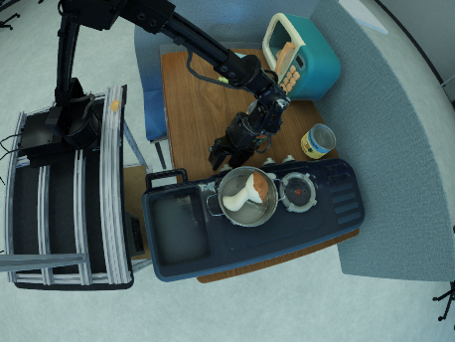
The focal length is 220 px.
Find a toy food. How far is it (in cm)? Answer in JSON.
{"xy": [257, 190], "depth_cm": 33.1}
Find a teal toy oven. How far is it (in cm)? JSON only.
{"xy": [306, 62], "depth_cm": 38.5}
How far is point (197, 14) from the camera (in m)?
0.510
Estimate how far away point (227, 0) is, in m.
0.509
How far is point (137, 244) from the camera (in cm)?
75.5
